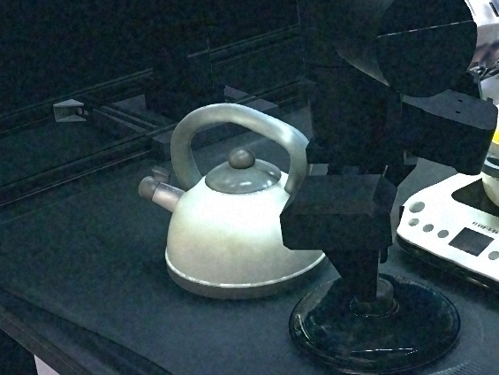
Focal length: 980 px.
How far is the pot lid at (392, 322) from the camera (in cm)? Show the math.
Real size ≈ 11.4 cm
Edges: (288, 332), (459, 316)
Size in the image = √((459 − 288)² + (332 − 316)²) = 172 px
Depth = focal length × real size / size in the image = 980 × 11.4 / 172 = 65.0 cm
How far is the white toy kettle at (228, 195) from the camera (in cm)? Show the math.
Real size ≈ 14.2 cm
Edges: (213, 104), (245, 299)
Size in the image = √((245 − 213)² + (299 − 104)²) = 198 px
Depth = focal length × real size / size in the image = 980 × 14.2 / 198 = 70.3 cm
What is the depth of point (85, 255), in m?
0.774
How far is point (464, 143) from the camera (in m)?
0.571
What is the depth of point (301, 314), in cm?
65.6
